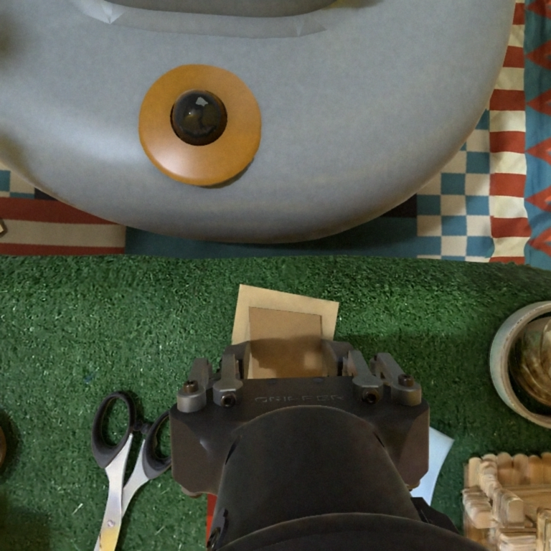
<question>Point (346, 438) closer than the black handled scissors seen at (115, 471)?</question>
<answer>yes</answer>
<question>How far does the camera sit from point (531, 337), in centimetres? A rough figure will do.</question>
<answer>~22 centimetres</answer>
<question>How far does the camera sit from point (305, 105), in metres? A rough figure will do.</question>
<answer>~0.25 metres</answer>
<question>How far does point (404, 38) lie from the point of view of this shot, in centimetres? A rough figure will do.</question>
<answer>~26 centimetres</answer>
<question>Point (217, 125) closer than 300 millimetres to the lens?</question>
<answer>yes</answer>
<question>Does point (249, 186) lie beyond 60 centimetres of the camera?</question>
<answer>no</answer>
